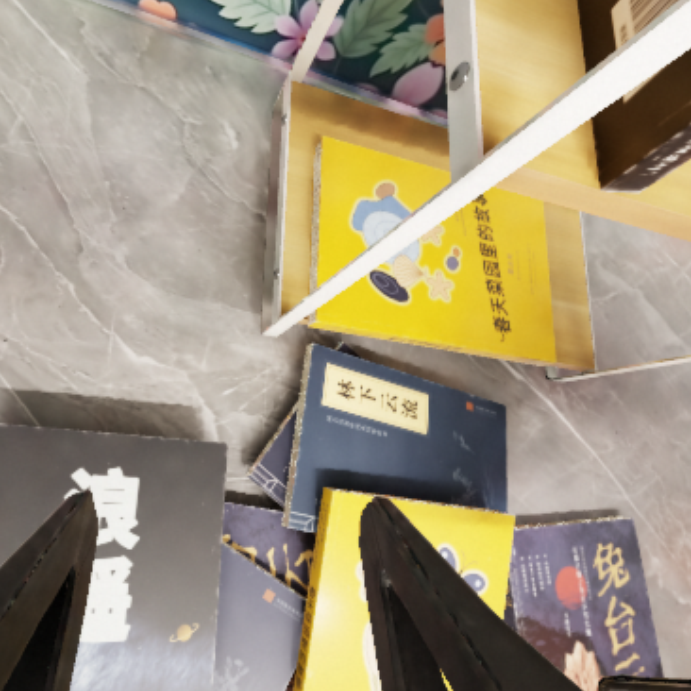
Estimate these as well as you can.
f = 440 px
the spot at pixel column 38, row 10 distance from viewpoint ... 29 centimeters
the dark blue book near column 353, row 437 z-depth ... 32 centimeters
camera proximity the spot at pixel column 625, row 31 vs the spot at pixel column 282, row 308 ... The spot at pixel column 625, row 31
the spot at pixel column 335, row 406 vs the spot at pixel column 514, row 84 nearer ... The spot at pixel column 514, row 84
the spot at pixel column 282, row 308 ↔ the dark blue book near column 353, row 437 distance ... 10 centimeters
3D distance between the spot at pixel column 618, row 446 and the spot at pixel column 625, row 31 ... 41 centimeters
